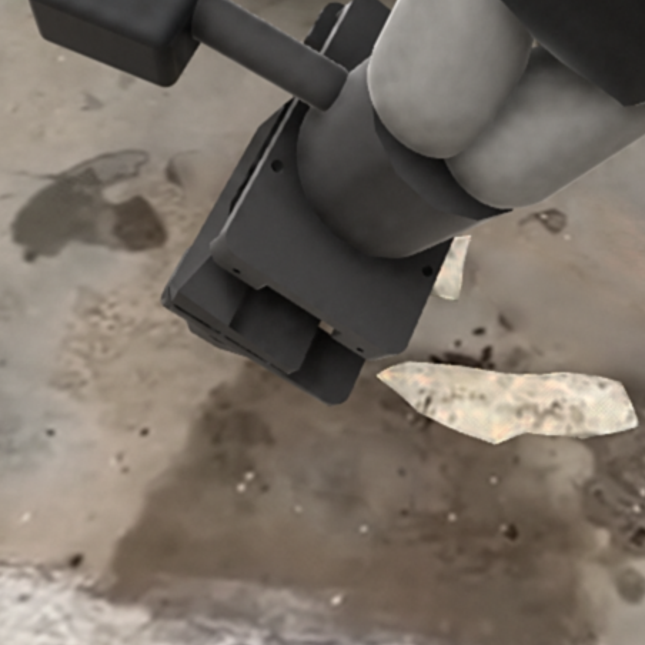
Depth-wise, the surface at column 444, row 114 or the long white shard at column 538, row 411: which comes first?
The surface at column 444, row 114.
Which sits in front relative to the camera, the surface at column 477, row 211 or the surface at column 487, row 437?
The surface at column 477, row 211.
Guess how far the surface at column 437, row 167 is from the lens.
26.0 cm.
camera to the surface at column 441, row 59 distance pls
23.5 cm.
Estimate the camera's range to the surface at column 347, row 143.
26.6 cm.
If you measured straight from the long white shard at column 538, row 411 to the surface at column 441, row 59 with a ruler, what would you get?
18.5 cm.
